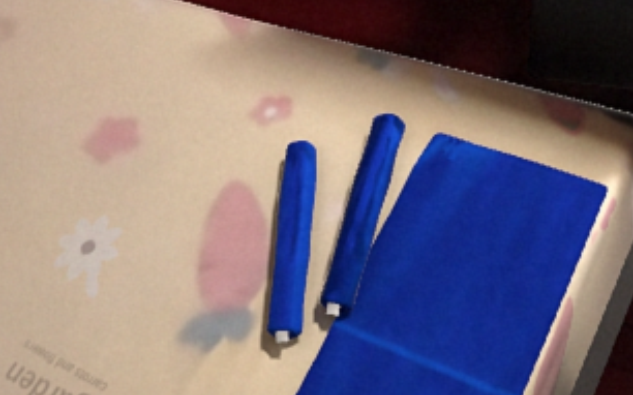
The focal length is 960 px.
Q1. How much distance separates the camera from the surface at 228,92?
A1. Around 1.66 metres

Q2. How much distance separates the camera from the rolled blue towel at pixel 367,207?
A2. Around 1.41 metres

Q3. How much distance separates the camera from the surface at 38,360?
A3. Around 1.51 metres

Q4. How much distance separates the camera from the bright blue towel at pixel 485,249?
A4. Around 1.36 metres

